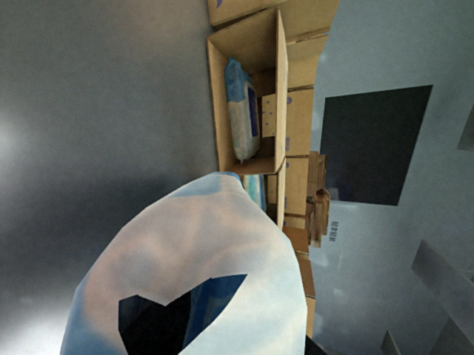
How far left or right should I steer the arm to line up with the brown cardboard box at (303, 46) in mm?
right: 119

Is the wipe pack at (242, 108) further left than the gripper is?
no

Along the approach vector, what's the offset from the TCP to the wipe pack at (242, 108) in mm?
180

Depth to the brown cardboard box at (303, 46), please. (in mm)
253

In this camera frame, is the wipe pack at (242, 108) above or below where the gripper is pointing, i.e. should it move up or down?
up

